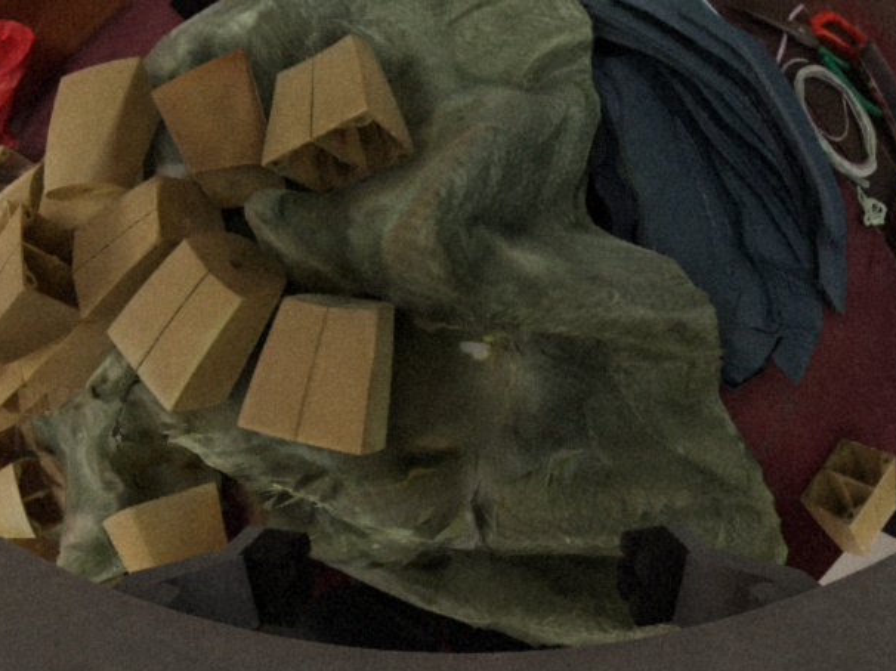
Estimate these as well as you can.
- Which is closest to the pincers, the tapered block @ 317,392 or the tapered hollow block @ 324,101? Answer in a sentence.
- My pick is the tapered block.
- How far forward along the gripper's axis does point 67,380 sit relative to the gripper's fingertips? Tell me briefly.
- 9.2 centimetres or so.
- Is my hand nearer to point 507,188 or to point 685,450? Tell me briefly.
- Point 507,188.
